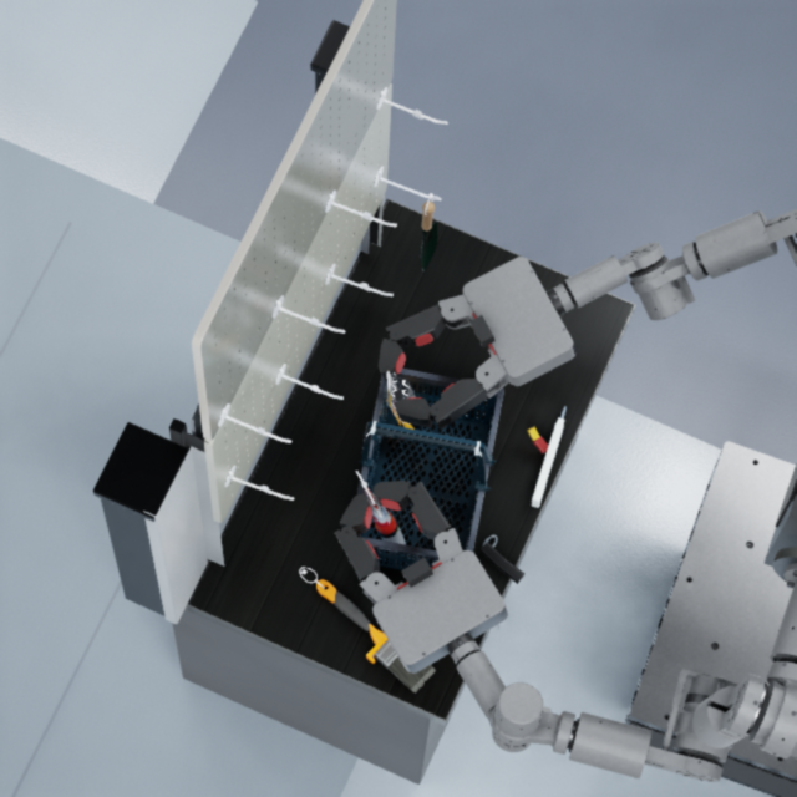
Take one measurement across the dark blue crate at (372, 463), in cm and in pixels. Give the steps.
Real span ≈ 19.7 cm
Opposite edges: (362, 447), (489, 470)
Span in the image = √((489 - 362)² + (470 - 447)²) = 129 px
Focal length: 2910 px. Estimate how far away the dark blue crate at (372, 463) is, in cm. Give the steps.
Distance from the camera = focal length · real span / span in the image = 2910 · 19.7 / 129 = 444.4 cm
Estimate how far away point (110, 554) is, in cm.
530.8
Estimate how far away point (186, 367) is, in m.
5.43
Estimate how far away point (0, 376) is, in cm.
541.4
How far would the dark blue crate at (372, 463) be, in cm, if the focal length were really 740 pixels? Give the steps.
Distance from the camera = focal length · real span / span in the image = 740 · 19.7 / 129 = 113.0 cm
